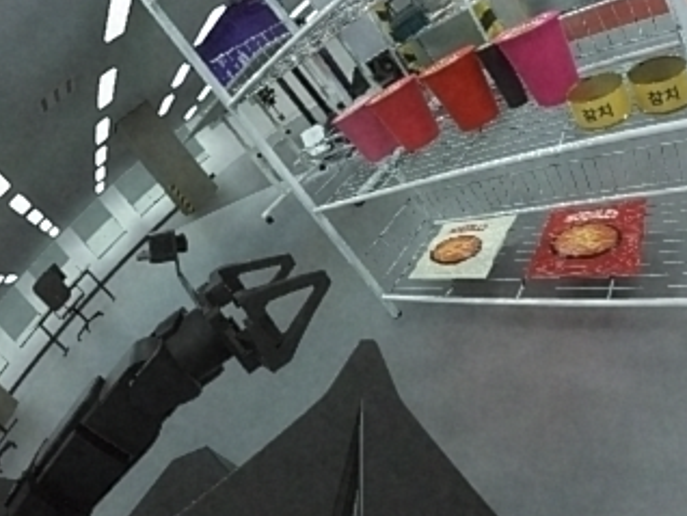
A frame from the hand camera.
How far does the orange red container @ (461, 74) sit from the magenta container @ (545, 63)?
=> 13.7 centimeters
The spot at pixel (379, 109) or the magenta container @ (545, 63), which one's closer?
=> the magenta container @ (545, 63)
depth from camera for the white noodle packet @ (472, 249)
=> 73.5 centimeters
Please compute the straight-line distance between the spot at pixel (379, 109) and the white noodle packet @ (472, 249).
=> 32.3 centimeters
